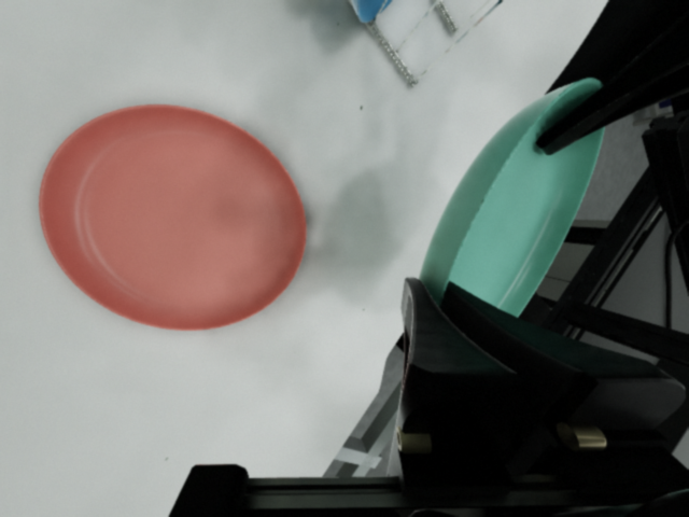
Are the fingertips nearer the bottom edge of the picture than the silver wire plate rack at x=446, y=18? yes
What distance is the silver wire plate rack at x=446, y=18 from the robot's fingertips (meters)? 0.334 m
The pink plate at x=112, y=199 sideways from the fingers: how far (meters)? 0.241 m left
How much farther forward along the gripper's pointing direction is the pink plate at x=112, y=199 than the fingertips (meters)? 0.094 m
